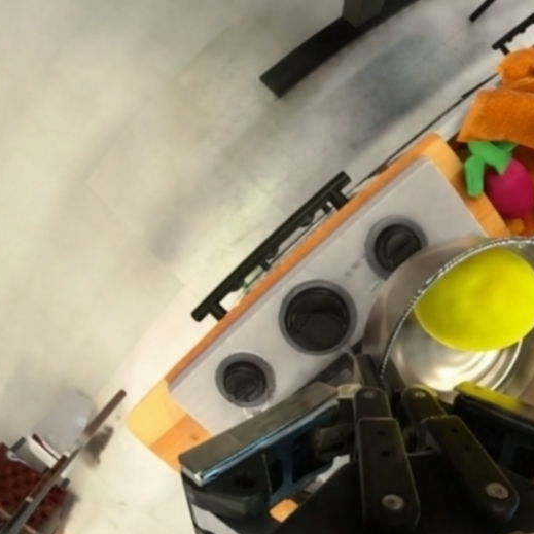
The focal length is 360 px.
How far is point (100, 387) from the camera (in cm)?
95.1
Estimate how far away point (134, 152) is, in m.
0.77
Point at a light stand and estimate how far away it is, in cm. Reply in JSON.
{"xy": [483, 7], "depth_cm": 60.3}
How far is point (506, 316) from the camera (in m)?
0.14
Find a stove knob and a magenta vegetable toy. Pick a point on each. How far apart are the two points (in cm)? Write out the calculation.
Stove knob: pixel (308, 321), depth ≈ 25.1 cm
Magenta vegetable toy: pixel (498, 185), depth ≈ 26.3 cm
Offset across the image ≈ 19.8 cm
Depth offset = 26.3 − 25.1 = 1.2 cm
Total distance = √(offset across the image² + depth offset²) = √(19.8² + 1.2²) = 19.8 cm
